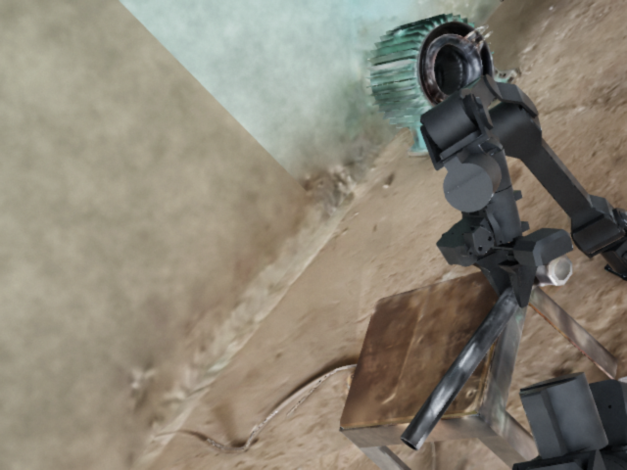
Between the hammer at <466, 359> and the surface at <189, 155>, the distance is 1.32 meters.
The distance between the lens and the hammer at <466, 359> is 1.07 meters.
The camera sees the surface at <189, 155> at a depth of 2.24 meters.
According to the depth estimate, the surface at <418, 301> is 1.33 meters from the camera.
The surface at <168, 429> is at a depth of 2.24 meters.
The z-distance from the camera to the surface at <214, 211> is 2.28 meters.
